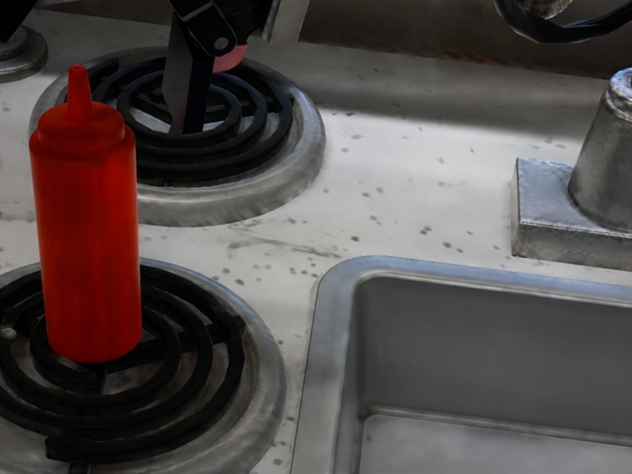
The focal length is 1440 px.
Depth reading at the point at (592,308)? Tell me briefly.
It's roughly 0.593 metres from the lens.
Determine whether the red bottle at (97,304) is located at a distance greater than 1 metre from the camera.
no
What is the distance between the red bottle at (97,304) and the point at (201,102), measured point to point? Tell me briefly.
Estimated: 0.083 metres.
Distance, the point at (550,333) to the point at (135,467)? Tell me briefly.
Somewhere around 0.198 metres.
